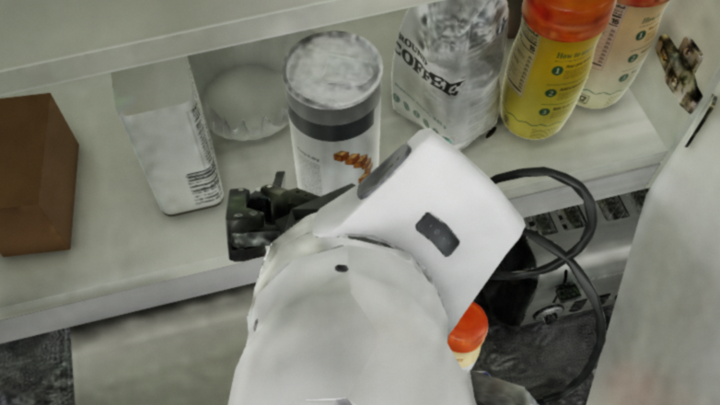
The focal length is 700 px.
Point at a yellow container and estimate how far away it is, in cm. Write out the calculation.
Pixel: (539, 60)
Endpoints: (506, 65), (581, 90)
Apparent size = √((581 − 506)² + (90 − 65)²) = 79 px
Physical size ≈ 7.3 cm
Distance = focal length × physical size / apparent size = 700 × 7.3 / 79 = 64.7 cm
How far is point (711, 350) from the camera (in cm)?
37.2
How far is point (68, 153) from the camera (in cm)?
70.7
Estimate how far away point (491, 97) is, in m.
0.670
